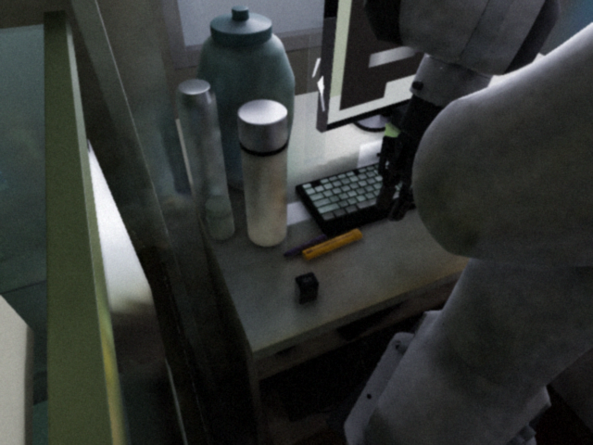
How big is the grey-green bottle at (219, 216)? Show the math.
Actual size: about 7.3 cm
Opposite edges: (217, 195), (223, 239)
Size in pixels = sqrt((223 - 217)^2 + (239 - 195)^2) = 44 px
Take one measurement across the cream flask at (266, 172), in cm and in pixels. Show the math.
Actual size: about 6.1 cm
Opposite edges: (242, 172), (287, 172)
Size in pixels = 287 - 242 = 45 px
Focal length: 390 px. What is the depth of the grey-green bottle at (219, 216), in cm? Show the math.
Distance = focal length * actual size / size in pixels = 390 * 7.3 / 44 = 64.7 cm
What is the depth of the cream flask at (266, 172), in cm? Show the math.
Distance = focal length * actual size / size in pixels = 390 * 6.1 / 45 = 52.9 cm
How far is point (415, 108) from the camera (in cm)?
50.7
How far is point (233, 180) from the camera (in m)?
0.715
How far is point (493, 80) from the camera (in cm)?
107.4
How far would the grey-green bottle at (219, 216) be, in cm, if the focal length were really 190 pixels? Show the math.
Distance = focal length * actual size / size in pixels = 190 * 7.3 / 44 = 31.5 cm
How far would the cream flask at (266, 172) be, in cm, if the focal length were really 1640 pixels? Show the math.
Distance = focal length * actual size / size in pixels = 1640 * 6.1 / 45 = 222.3 cm
